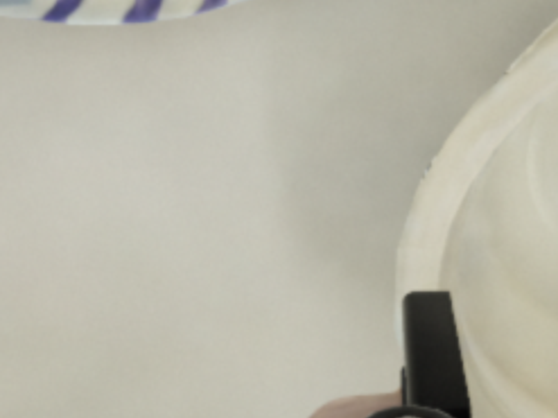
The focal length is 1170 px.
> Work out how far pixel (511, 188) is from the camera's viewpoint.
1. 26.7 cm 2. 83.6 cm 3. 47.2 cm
1.
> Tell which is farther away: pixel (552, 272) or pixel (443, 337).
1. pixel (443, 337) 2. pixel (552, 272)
2.
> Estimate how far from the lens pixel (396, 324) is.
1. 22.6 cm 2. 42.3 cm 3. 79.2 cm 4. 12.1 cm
1.
